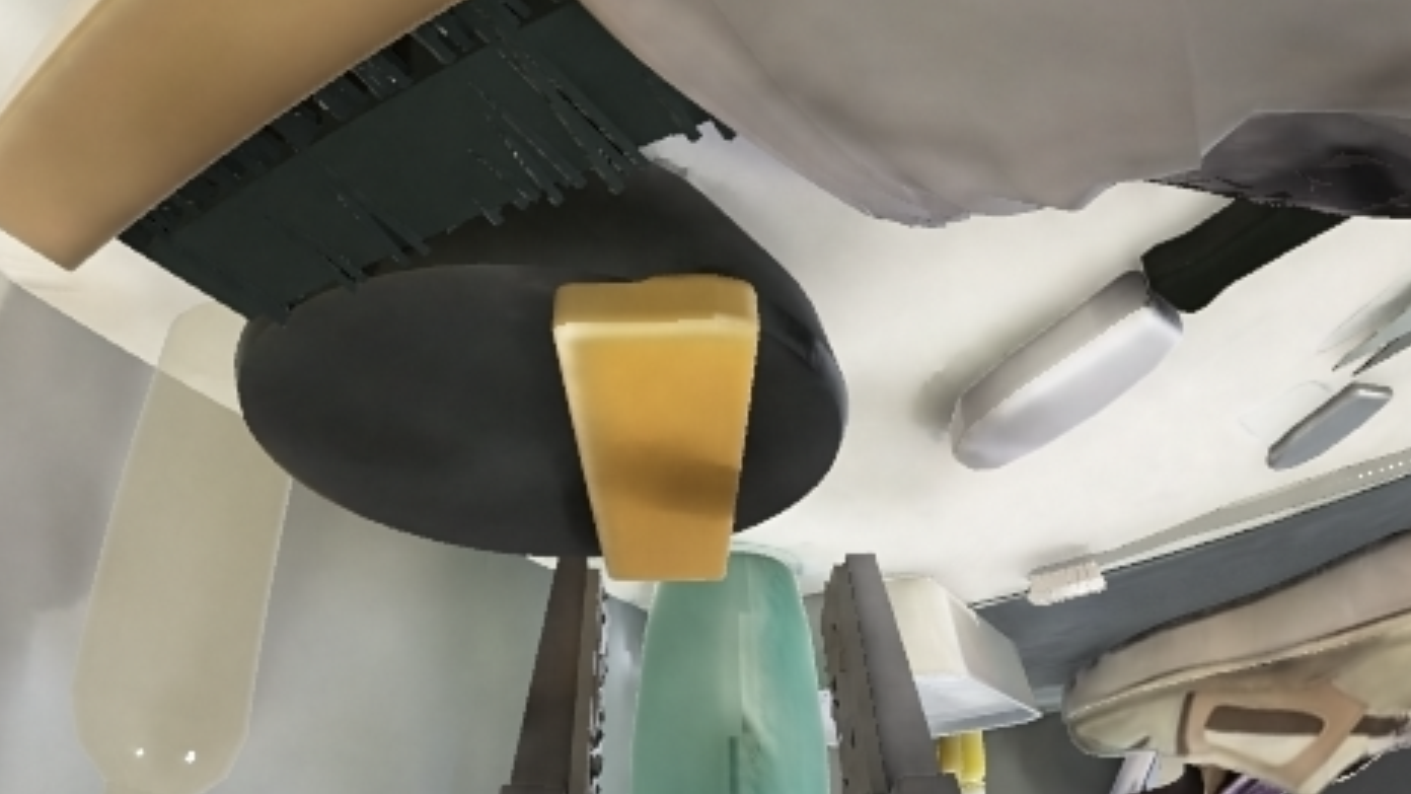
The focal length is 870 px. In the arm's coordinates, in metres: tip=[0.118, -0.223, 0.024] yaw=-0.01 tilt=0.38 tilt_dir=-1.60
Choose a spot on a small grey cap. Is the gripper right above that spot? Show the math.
Small grey cap: at (1333, 424)
Spot straight below the gripper: (714, 507)
Error right in the picture ≈ 0.188 m
Error up in the picture ≈ -0.054 m (measured in the arm's xy plane; from this camera angle, the point appears above the landing spot)
Picture right, in the arm's axes = (cos(yaw), sin(yaw)) = (cos(-0.01), sin(-0.01)) = (1.000, -0.010)
Picture up, in the arm's axes = (-sin(yaw), cos(yaw)) = (0.010, 1.000)
Move = error right · picture right + error up · picture up = 0.188 · (1.000, -0.010) + (-0.054) · (0.010, 1.000) = (0.187, -0.056) m
Goal = tip + move = (0.118, -0.223) + (0.187, -0.056) = (0.305, -0.279) m
Distance to move = √(0.187² + (-0.056)²) = 0.195 m
Lined up (within 0.02 m)? 0.195 ≥ 0.02, so no
